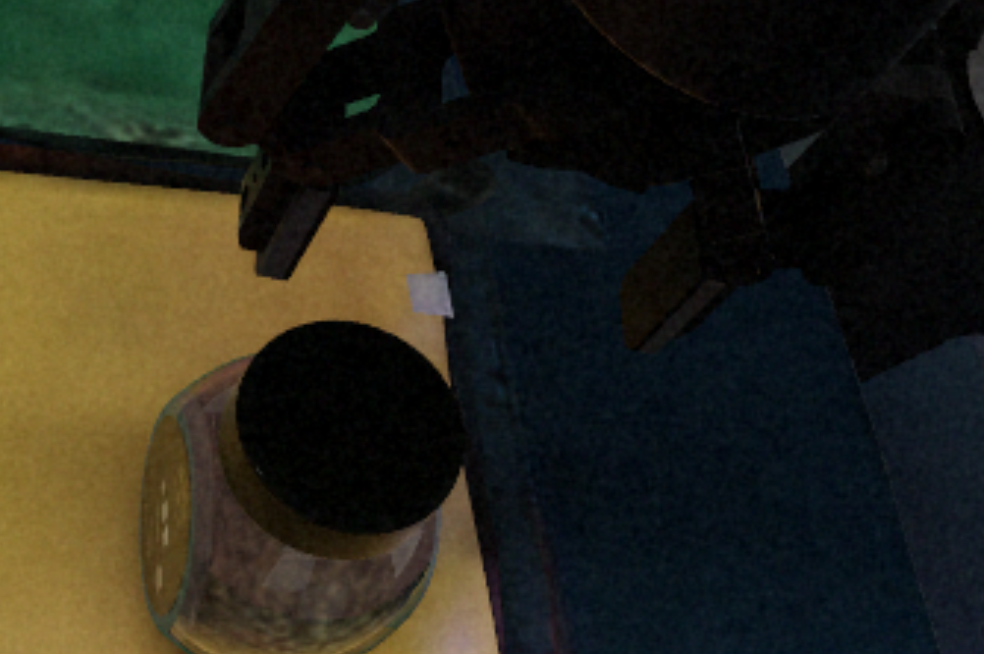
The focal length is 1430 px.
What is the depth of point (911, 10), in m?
0.224
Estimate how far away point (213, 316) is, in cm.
50.0
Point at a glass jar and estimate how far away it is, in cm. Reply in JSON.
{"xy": [213, 602], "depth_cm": 38.4}
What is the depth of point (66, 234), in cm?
49.0
